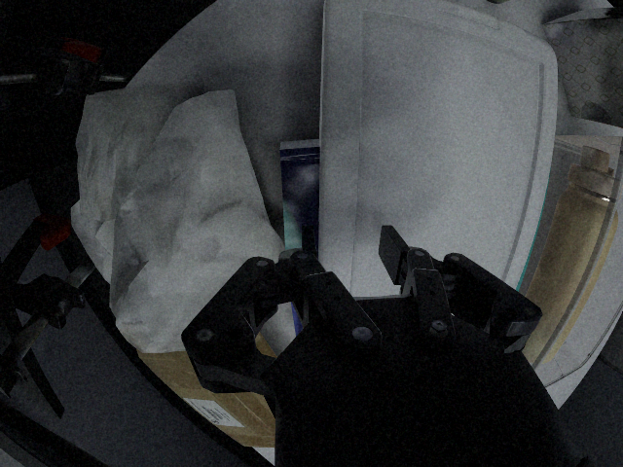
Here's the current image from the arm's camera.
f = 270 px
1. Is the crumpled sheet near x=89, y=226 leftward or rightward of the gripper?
left
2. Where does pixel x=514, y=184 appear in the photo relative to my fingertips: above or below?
above
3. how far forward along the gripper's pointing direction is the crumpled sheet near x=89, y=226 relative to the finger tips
5.7cm
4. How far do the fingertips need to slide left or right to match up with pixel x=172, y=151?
12.4cm to the left
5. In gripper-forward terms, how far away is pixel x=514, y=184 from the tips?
1.7cm
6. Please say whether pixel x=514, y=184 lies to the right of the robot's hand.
yes
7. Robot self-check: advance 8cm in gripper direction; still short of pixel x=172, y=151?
no
